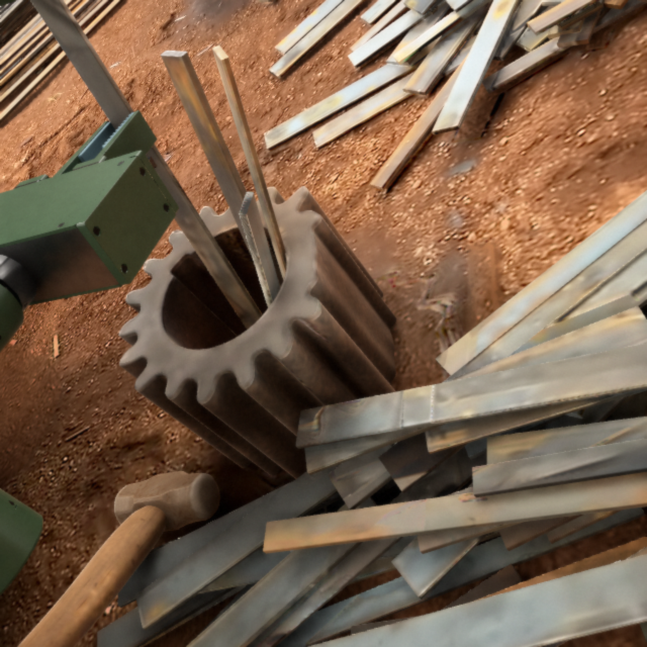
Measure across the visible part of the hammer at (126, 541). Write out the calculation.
True span ≈ 17.5 cm
Endpoints: (27, 635), (198, 473)
Apparent span = √((198 − 27)² + (635 − 473)²) = 236 px
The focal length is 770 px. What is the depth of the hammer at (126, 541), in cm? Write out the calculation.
Distance = focal length × true span ÷ apparent span = 770 × 17.5 ÷ 236 = 57.1 cm
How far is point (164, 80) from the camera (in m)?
1.151
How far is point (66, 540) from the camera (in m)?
0.722
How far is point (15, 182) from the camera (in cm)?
122.4
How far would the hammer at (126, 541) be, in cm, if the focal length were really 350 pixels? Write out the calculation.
Distance = focal length × true span ÷ apparent span = 350 × 17.5 ÷ 236 = 26.0 cm
